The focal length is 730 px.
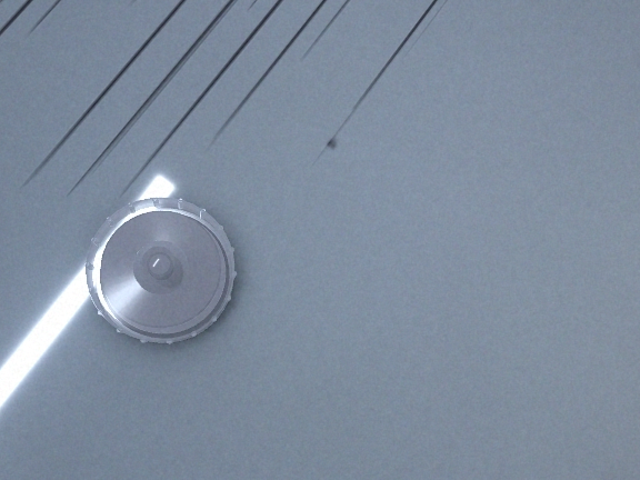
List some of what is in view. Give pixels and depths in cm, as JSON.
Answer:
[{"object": "translucent round cap", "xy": [187, 258], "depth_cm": 15.0}]

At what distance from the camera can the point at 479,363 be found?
0.571 feet

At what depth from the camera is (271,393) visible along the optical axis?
0.540 ft

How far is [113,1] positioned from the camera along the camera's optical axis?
0.557 feet

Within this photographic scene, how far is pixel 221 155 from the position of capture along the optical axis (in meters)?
0.17

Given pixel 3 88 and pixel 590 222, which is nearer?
pixel 3 88

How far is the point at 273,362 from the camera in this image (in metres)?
0.17

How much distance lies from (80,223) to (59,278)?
13 millimetres

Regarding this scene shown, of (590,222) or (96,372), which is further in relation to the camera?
(590,222)

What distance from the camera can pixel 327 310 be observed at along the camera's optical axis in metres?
0.17

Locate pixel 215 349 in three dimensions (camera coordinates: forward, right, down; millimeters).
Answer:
(164, -23, 25)

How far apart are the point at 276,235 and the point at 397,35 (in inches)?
2.33

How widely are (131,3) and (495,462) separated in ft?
0.45

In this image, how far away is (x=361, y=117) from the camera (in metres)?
0.18

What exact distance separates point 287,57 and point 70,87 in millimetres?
50

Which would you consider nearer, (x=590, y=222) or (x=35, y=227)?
(x=35, y=227)

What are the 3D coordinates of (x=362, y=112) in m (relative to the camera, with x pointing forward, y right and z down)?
(0.177, 0.010, -0.031)

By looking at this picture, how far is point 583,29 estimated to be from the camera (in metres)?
0.19
